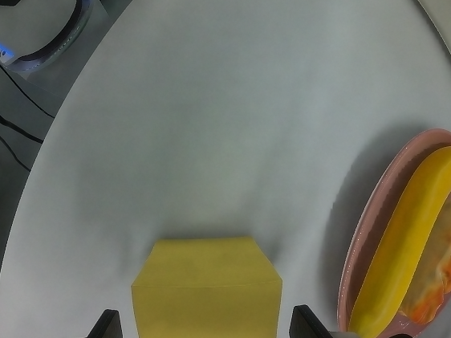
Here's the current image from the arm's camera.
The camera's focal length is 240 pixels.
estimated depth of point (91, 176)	14.2cm
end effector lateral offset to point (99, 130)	Left by 6.8cm
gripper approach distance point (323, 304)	3.0cm
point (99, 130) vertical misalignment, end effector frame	Up by 10.3cm
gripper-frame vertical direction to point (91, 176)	Up
